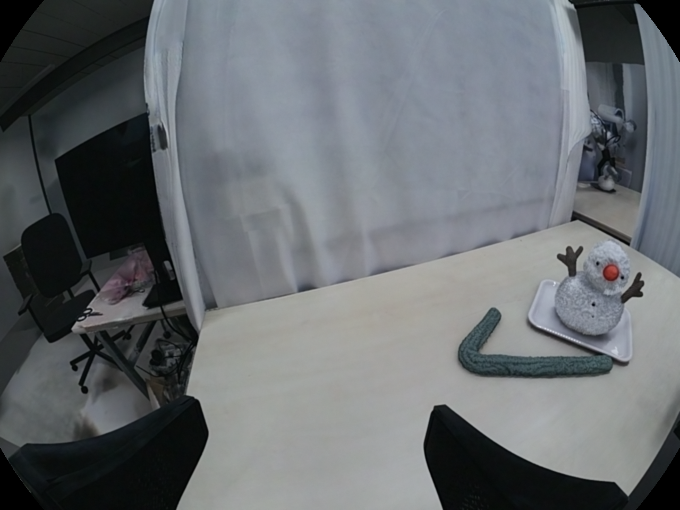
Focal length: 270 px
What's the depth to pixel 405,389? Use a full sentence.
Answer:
The distance from the camera to pixel 405,389 is 38.0 cm.
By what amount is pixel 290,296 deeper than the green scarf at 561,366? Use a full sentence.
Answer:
Depth-wise, pixel 290,296 exceeds the green scarf at 561,366 by 33.3 cm.
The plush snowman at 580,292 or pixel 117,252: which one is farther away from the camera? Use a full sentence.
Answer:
Between pixel 117,252 and the plush snowman at 580,292, the one that lies farther from the camera is pixel 117,252.
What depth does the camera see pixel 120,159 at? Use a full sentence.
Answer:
The distance between the lens and pixel 120,159 is 52.7 cm.
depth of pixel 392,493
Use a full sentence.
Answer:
By my estimate, pixel 392,493 is 23.6 cm from the camera.
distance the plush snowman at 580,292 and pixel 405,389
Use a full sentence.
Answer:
The distance of the plush snowman at 580,292 from pixel 405,389 is about 37.3 cm.
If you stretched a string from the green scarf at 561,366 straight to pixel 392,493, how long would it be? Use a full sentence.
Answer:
The straight-line distance between the green scarf at 561,366 and pixel 392,493 is 33.4 cm.
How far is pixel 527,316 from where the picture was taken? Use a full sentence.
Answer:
Along the camera's viewing axis, pixel 527,316 is 46.1 cm out.
